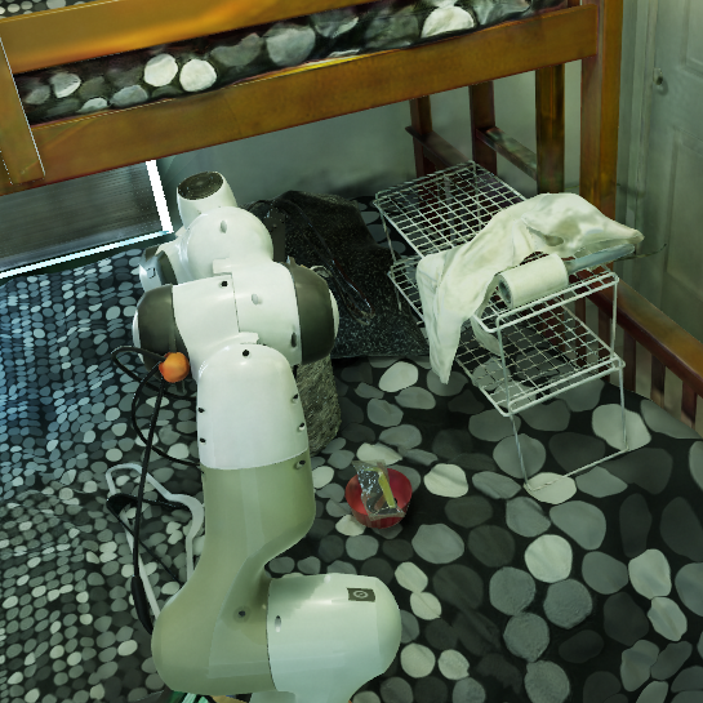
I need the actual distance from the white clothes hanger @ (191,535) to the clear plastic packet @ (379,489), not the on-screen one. 0.36 m
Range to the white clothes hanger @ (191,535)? 1.60 m
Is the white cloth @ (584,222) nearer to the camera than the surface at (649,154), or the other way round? The white cloth @ (584,222)
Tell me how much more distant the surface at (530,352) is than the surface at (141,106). 0.49 m
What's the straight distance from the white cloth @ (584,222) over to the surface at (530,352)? 0.46 m
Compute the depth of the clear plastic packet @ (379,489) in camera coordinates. 1.51 m
